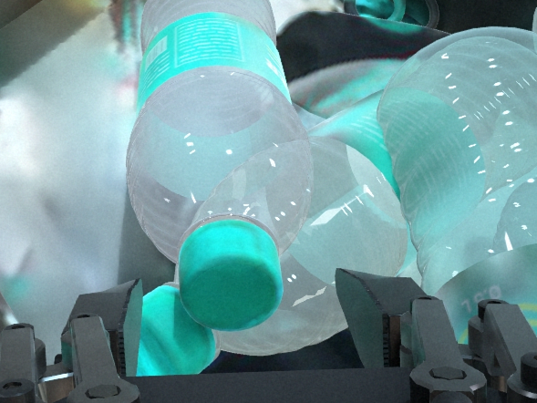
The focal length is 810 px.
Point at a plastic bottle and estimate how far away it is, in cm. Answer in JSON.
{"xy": [211, 18], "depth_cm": 33.8}
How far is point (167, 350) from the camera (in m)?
0.245
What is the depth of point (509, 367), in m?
0.129
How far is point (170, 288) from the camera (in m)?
0.260
